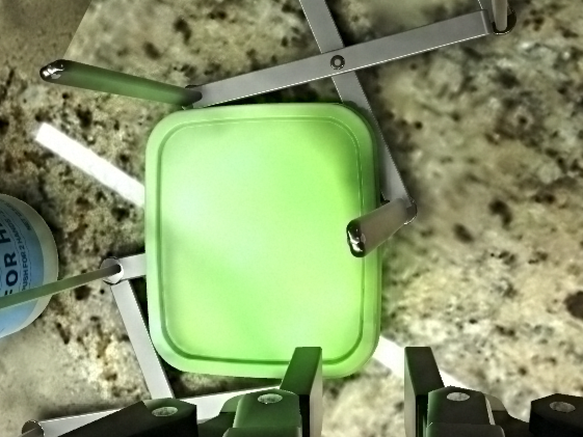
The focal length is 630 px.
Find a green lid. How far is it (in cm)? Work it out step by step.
Position in the image: (215, 200)
Edge pixels: (262, 103), (262, 377)
Size in the image = 377 - 103 = 274 px
True size ≈ 11.2 cm
Distance from the camera = focal length × true size / size in the image = 630 × 11.2 / 274 = 25.8 cm
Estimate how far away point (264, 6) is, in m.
0.27
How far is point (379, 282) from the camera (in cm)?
25.1
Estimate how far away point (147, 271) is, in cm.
26.8
